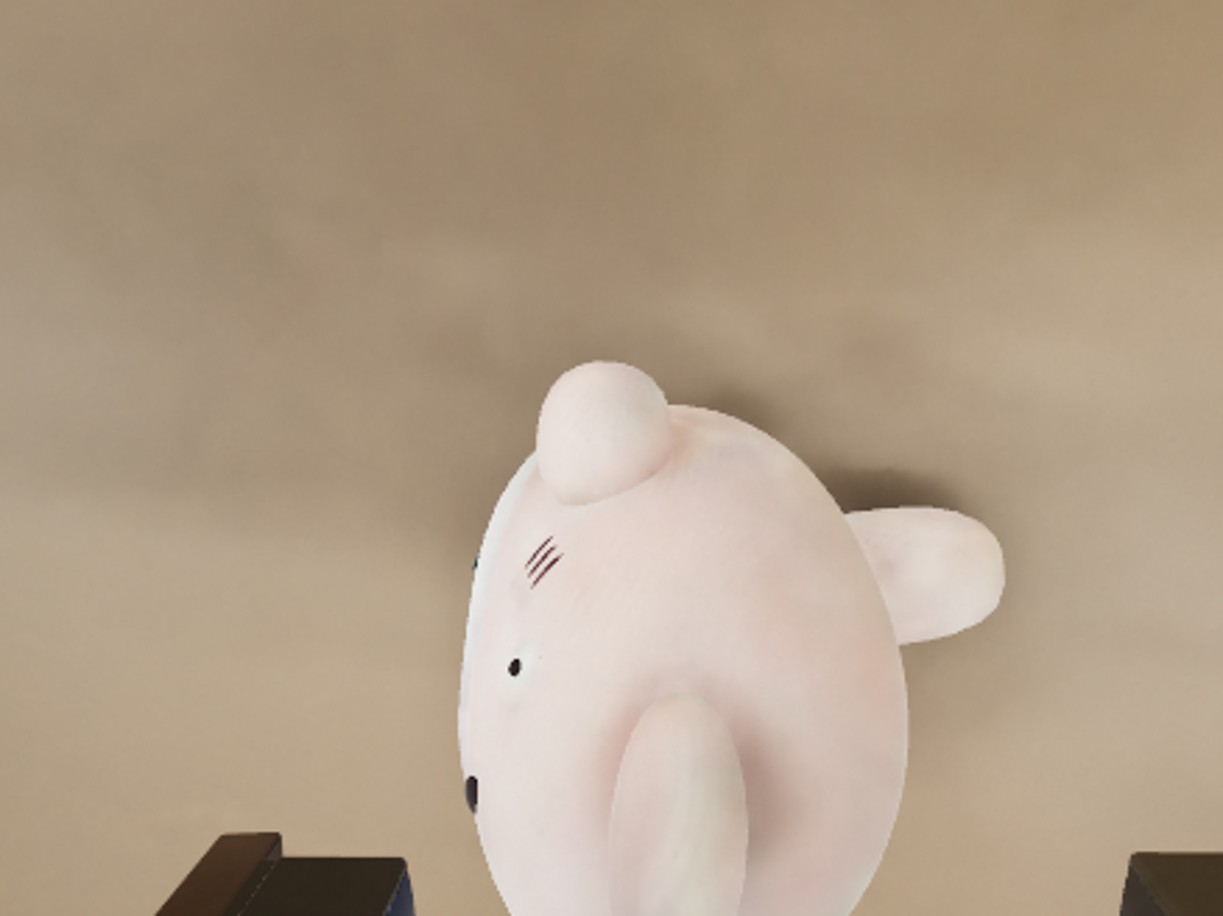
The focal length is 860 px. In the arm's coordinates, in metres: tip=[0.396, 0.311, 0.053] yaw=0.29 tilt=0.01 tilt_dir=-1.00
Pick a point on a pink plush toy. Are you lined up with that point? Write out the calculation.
Pink plush toy: at (724, 618)
Where the gripper would land: (738, 722)
Error right in the picture ≈ -0.001 m
Error up in the picture ≈ 0.010 m
Picture right, in the arm's axes = (cos(yaw), sin(yaw)) = (cos(0.29), sin(0.29)) = (0.958, 0.286)
Picture up, in the arm's axes = (-sin(yaw), cos(yaw)) = (-0.286, 0.958)
Move = error right * picture right + error up * picture up = -0.001 * (0.958, 0.286) + 0.010 * (-0.286, 0.958) = (-0.004, 0.009) m
New position = tip + move = (0.396, 0.311) + (-0.004, 0.009) = (0.392, 0.320) m
Length of the move = sqrt((-0.004)^2 + 0.009^2) = 0.010 m
Lined up (within 0.02 m)? 0.010 < 0.02, so yes
